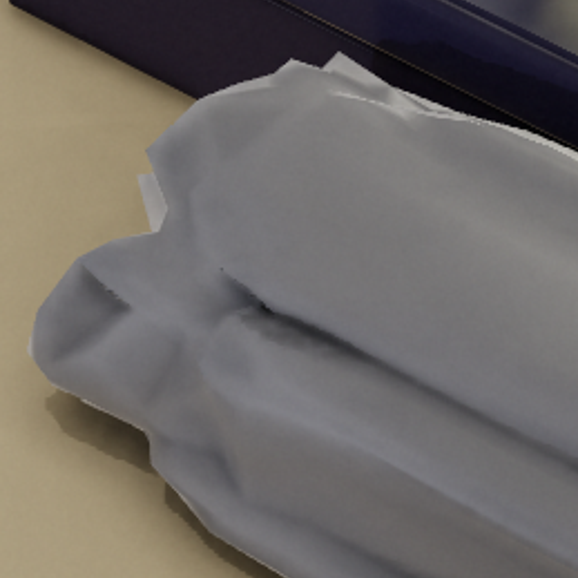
the surface at x=65, y=293 depth estimate ... 64.1 cm.
the surface at x=112, y=79 depth estimate ... 95.4 cm.
the surface at x=246, y=190 depth estimate ... 67.1 cm.
the surface at x=360, y=454 depth estimate ... 57.9 cm.
the surface at x=440, y=425 depth estimate ... 59.2 cm.
